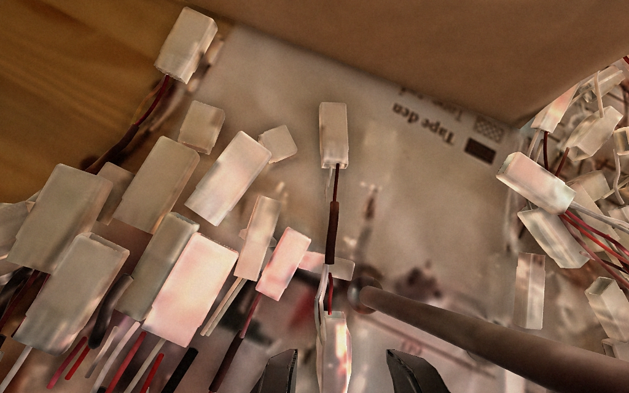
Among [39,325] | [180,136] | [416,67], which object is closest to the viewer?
[39,325]

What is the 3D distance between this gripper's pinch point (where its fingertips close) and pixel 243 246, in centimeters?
5.9

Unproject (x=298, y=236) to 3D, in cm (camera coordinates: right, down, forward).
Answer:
(-0.6, 1.5, 11.6)

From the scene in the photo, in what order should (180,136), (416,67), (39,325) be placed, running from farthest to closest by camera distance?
(416,67)
(180,136)
(39,325)

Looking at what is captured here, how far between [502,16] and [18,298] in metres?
0.18

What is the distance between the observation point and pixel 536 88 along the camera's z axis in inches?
5.44

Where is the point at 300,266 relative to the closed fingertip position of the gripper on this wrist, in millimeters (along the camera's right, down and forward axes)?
(-17, -33, 5)

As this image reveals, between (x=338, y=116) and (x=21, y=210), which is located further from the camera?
(x=338, y=116)

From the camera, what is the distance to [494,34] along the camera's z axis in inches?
4.70

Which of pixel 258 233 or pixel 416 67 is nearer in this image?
pixel 258 233

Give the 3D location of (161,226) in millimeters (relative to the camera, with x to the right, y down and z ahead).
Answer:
(-43, 8, 88)

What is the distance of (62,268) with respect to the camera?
0.08m

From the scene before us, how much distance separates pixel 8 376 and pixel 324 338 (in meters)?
0.09

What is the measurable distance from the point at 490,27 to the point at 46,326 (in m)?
0.17

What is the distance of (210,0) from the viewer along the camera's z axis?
14.6cm

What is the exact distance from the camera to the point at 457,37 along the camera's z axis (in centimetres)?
12.5

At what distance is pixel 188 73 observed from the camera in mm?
134

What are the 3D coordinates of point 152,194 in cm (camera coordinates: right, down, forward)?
(-4.8, 0.0, 9.2)

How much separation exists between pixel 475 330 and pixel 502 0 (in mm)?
110

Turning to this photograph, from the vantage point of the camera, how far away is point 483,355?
0.06m

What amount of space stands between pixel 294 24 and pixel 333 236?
100mm

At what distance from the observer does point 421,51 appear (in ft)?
0.45

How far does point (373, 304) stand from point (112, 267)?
0.09m

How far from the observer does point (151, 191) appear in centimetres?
9.2

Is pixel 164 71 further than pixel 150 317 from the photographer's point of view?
Yes

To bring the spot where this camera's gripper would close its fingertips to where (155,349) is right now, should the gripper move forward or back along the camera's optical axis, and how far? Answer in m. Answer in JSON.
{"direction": "back", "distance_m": 0.033}

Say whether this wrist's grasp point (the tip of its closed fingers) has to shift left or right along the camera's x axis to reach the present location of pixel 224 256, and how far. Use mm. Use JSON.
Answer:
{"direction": "left", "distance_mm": 37}
